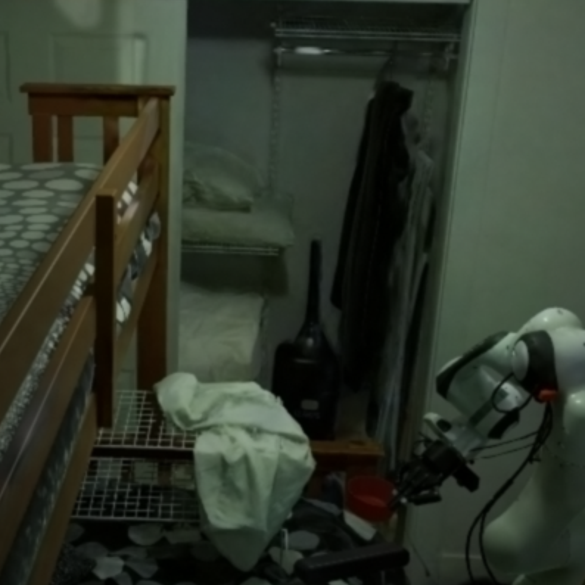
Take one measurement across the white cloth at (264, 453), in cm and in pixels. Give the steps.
Real span ≈ 27.1 cm
Opposite edges: (191, 478), (308, 439)
Span in pixels = √((308 − 191)² + (478 − 439)²) = 123 px
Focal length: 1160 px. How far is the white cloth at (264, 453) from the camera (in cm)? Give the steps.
Depth = focal length × real span / span in pixels = 1160 × 27.1 / 123 = 255.6 cm
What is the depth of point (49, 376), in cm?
147.0
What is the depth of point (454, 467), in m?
2.418
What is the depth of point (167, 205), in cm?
280.6
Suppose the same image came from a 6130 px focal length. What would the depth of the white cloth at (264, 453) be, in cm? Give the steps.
Depth = focal length × real span / span in pixels = 6130 × 27.1 / 123 = 1350.6 cm
